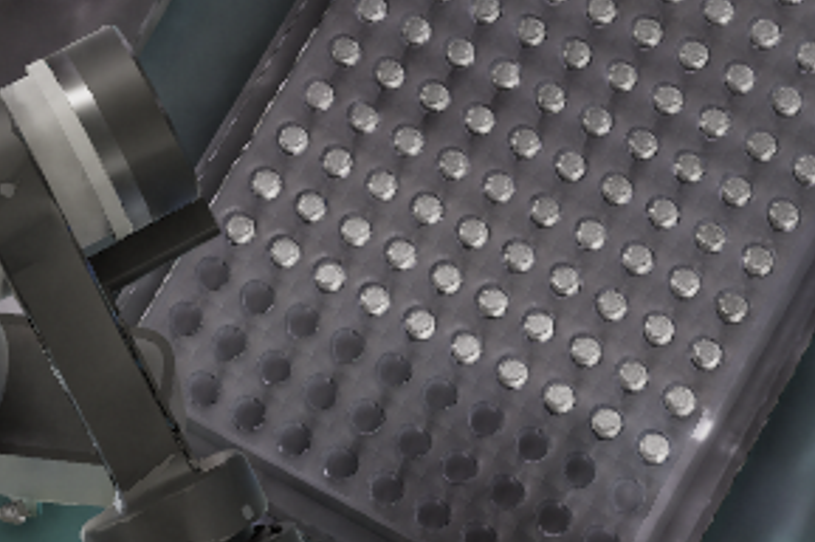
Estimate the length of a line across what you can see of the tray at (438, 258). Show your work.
True size ≈ 21.9 cm
Edges: (257, 66), (797, 362)
Apparent size = √((797 − 257)² + (362 − 66)²) = 616 px
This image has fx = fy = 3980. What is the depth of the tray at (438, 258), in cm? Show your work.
Distance = focal length × true size ÷ apparent size = 3980 × 21.9 ÷ 616 = 141.5 cm
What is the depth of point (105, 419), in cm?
112.4
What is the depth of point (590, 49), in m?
1.439
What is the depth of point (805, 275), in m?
1.403
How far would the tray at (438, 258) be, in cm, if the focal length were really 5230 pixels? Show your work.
Distance = focal length × true size ÷ apparent size = 5230 × 21.9 ÷ 616 = 185.9 cm
